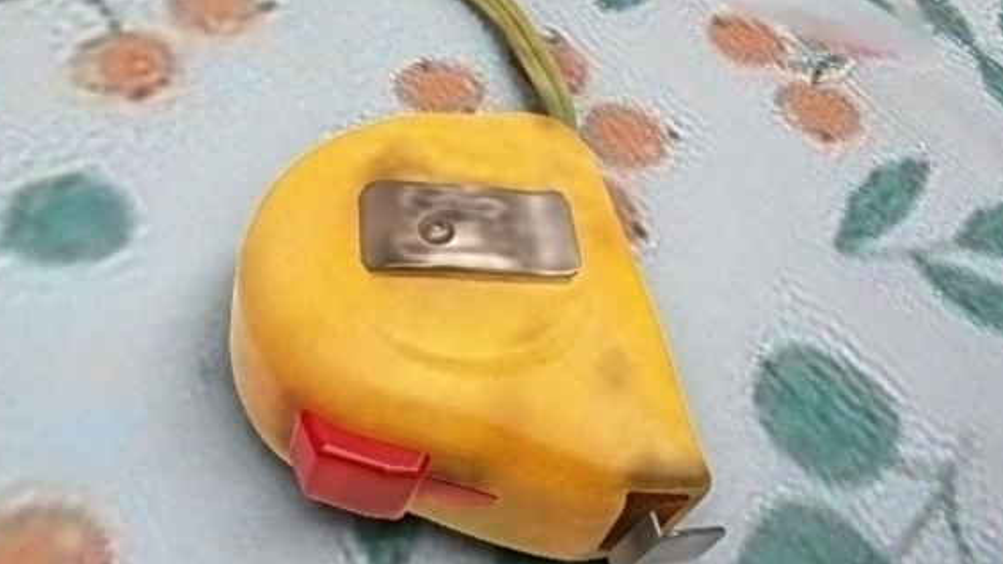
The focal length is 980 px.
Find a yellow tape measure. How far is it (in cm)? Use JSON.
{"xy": [393, 315], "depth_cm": 14.5}
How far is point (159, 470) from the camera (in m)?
0.16
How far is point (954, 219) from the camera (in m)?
0.24
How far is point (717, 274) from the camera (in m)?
0.21
